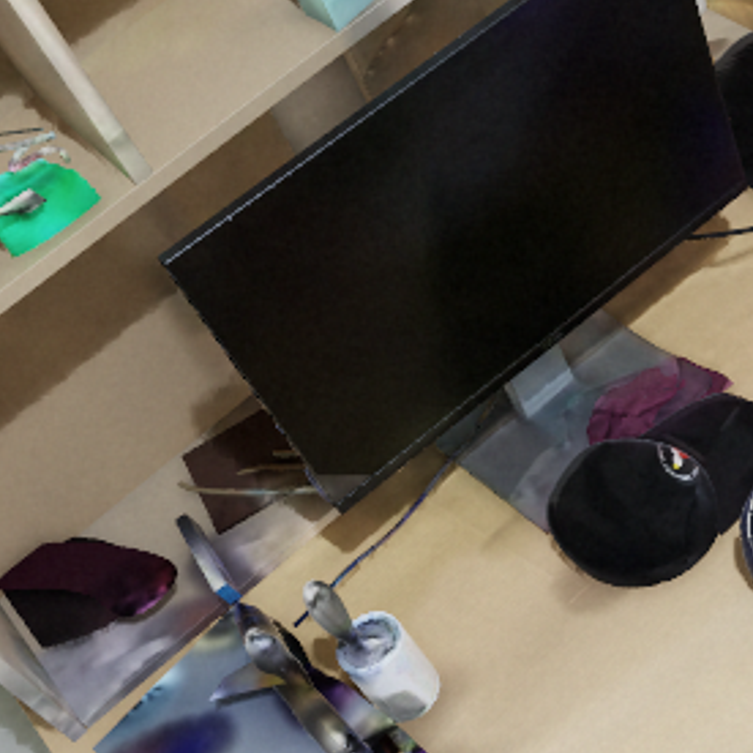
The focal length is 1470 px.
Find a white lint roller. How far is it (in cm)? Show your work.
Pixel: (364, 642)
Endpoints: (342, 668), (398, 621)
Apparent size = sqrt((398 - 342)**2 + (668 - 621)**2) = 73 px
Physical size ~ 6.7 cm
Depth = focal length * physical size / apparent size = 1470 * 6.7 / 73 = 134.9 cm
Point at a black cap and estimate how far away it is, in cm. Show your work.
Pixel: (680, 495)
Endpoints: (625, 439), (722, 537)
Apparent size = sqrt((722 - 625)**2 + (537 - 439)**2) = 138 px
Physical size ~ 13.8 cm
Depth = focal length * physical size / apparent size = 1470 * 13.8 / 138 = 147.0 cm
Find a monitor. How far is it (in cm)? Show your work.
Pixel: (536, 200)
Endpoints: (289, 441), (729, 120)
Apparent size = sqrt((729 - 289)**2 + (441 - 120)**2) = 545 px
Physical size ~ 52.9 cm
Depth = focal length * physical size / apparent size = 1470 * 52.9 / 545 = 142.7 cm
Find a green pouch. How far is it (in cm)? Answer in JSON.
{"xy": [17, 211], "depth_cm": 120.3}
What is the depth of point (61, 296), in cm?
151.5
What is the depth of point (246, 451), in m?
1.69
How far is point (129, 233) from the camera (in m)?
1.53
